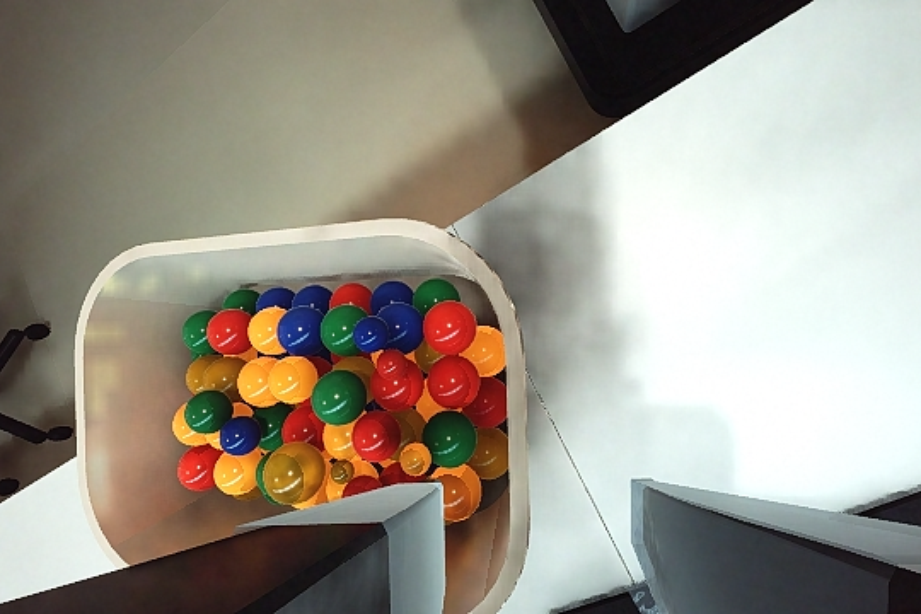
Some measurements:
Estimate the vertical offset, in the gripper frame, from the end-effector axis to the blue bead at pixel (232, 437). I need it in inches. 0.5 in down
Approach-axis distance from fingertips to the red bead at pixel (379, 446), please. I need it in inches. 1.9 in
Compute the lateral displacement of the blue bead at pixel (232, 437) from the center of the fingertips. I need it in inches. 3.8 in left
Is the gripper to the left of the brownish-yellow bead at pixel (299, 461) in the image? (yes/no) No
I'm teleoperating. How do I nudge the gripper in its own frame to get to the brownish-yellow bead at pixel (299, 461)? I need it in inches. 2.7 in left, then 0.6 in down, then 2.2 in forward
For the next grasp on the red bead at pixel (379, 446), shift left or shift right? Left
